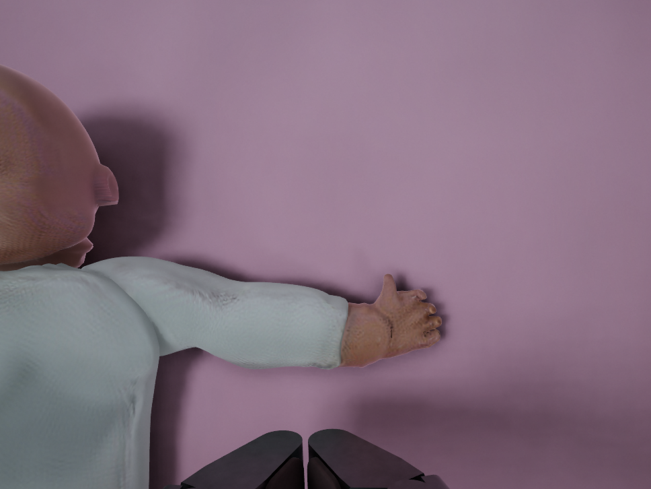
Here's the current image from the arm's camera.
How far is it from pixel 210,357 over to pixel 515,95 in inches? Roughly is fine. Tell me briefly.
Taking depth into account, pixel 210,357 and pixel 515,95 are 12 inches apart.
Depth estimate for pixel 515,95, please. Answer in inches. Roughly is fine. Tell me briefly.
The z-distance from the camera to pixel 515,95 is 13 inches.
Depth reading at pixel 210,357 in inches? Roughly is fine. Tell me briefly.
The depth of pixel 210,357 is 11 inches.
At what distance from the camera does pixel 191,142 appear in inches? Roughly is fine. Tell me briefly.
Measured from the camera, pixel 191,142 is 13 inches away.
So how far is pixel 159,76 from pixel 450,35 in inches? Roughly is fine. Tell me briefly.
The segment joining pixel 159,76 and pixel 450,35 has a length of 9 inches.
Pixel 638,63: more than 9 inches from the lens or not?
yes
